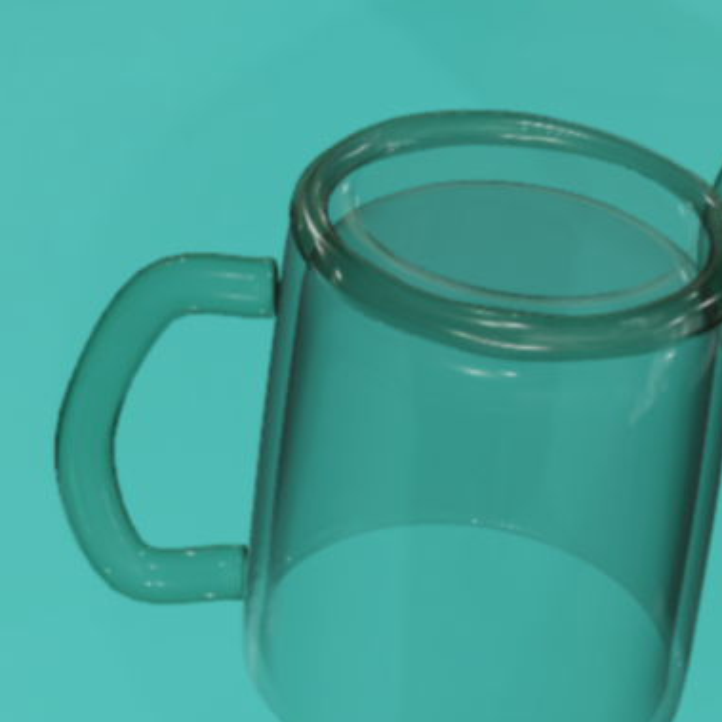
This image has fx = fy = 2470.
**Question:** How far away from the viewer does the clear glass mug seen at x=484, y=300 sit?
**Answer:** 0.300 meters.

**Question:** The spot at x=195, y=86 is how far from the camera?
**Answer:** 0.510 meters.

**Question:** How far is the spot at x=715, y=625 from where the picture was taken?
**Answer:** 0.372 meters.

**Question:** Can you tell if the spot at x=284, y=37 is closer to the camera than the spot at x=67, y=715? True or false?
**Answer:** False.

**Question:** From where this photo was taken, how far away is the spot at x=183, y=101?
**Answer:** 0.504 meters.

